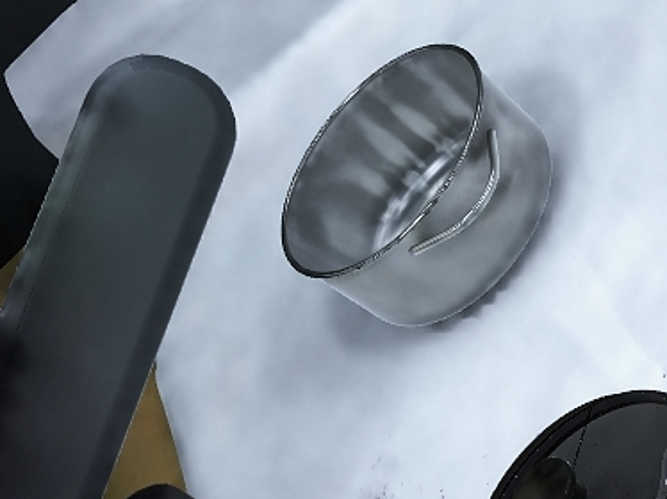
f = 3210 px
The estimated width of the silver metal pot seen at (411, 168) is 0.11 meters.
The silver metal pot seen at (411, 168) has a depth from the camera of 1.49 meters.
